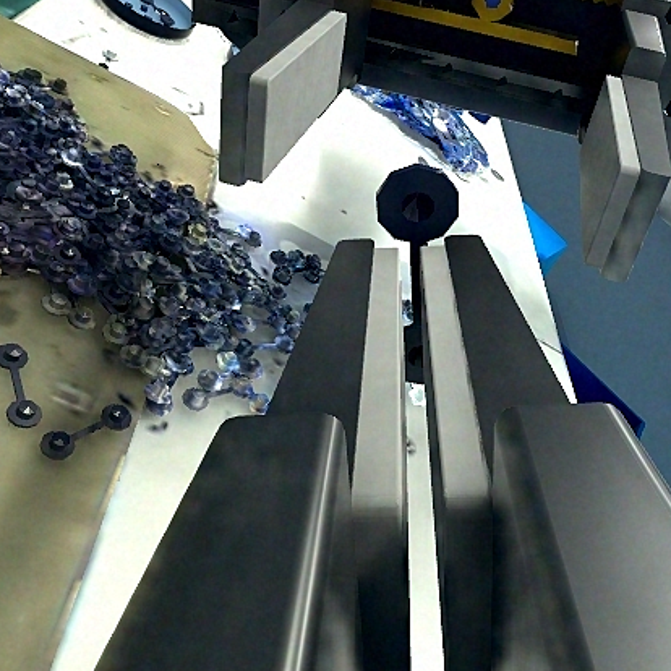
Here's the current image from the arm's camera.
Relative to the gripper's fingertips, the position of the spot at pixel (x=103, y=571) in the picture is lower.
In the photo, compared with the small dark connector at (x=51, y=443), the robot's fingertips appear higher.
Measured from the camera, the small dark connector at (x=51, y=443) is 21.8 centimetres away.
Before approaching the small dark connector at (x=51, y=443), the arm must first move 10.6 centimetres left and 8.7 centimetres down.
